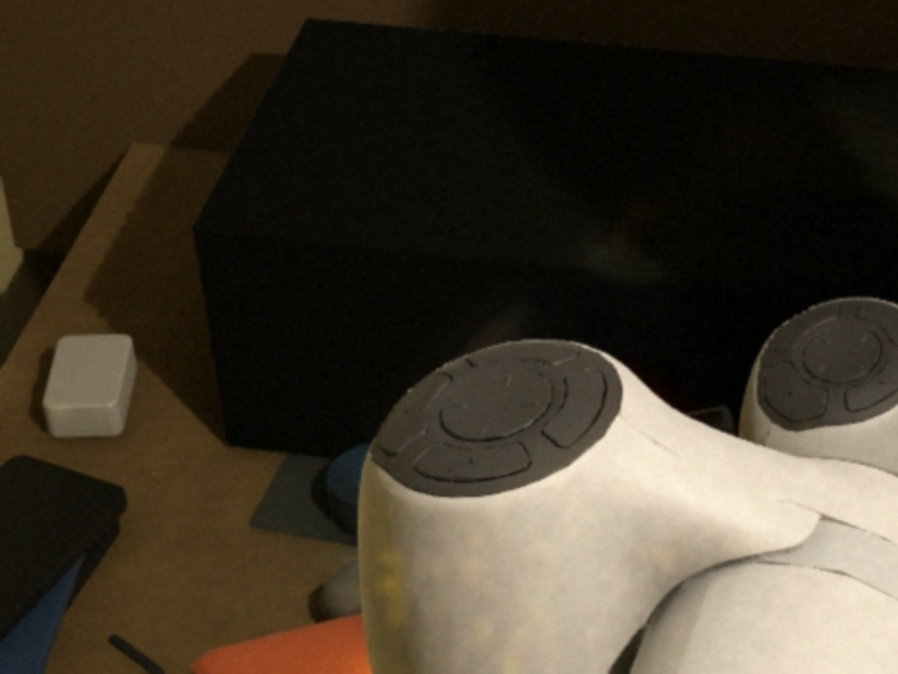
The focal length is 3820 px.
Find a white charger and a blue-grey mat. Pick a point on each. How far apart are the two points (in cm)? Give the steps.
White charger: at (83, 406), depth ≈ 196.8 cm
Blue-grey mat: at (299, 503), depth ≈ 193.0 cm
Gap across the image ≈ 12.5 cm
Depth gap = 196.8 − 193.0 = 3.8 cm
Straight-line distance = √(gap across the image² + depth gap²) = √(12.5² + 3.8²) = 13.1 cm
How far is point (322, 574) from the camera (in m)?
1.889
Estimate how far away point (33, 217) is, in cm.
224.9
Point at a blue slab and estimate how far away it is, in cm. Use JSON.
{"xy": [16, 646], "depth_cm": 183.2}
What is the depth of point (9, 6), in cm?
215.4
